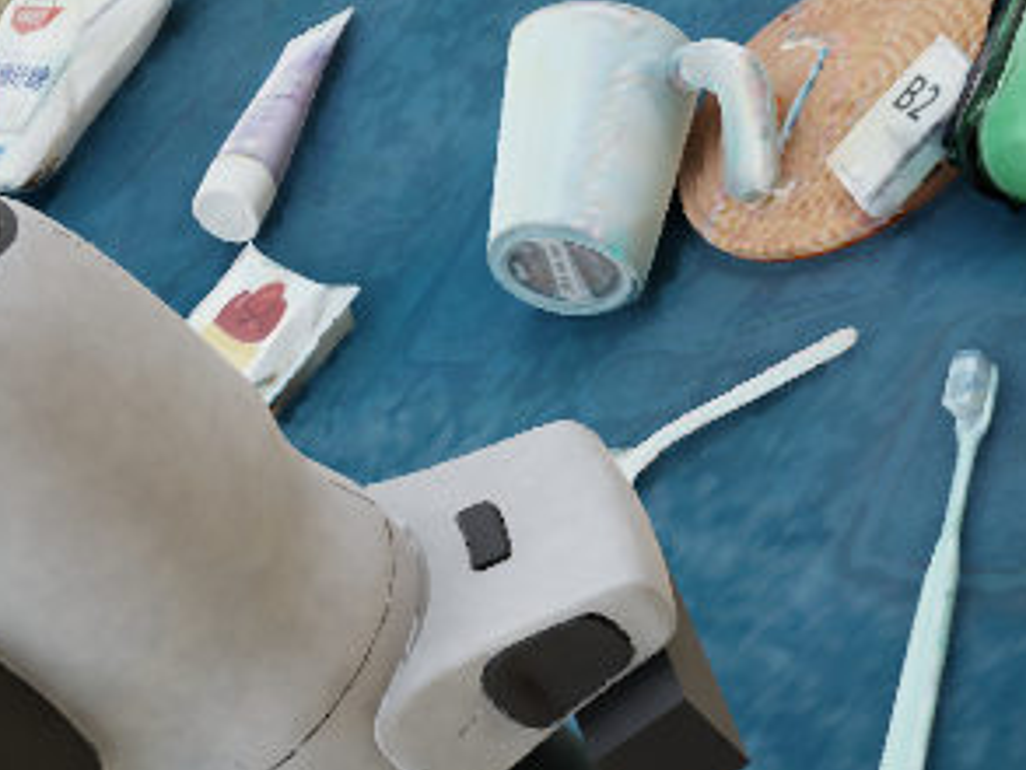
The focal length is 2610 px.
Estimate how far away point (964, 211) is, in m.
0.940
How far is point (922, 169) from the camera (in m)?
0.944
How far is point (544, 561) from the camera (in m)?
0.562
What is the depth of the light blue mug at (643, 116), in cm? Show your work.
True size ≈ 11.9 cm
Edges: (623, 304), (655, 14)
Size in the image = √((655 - 623)² + (304 - 14)²) = 292 px
Depth = focal length · true size / size in the image = 2610 · 11.9 / 292 = 106.4 cm
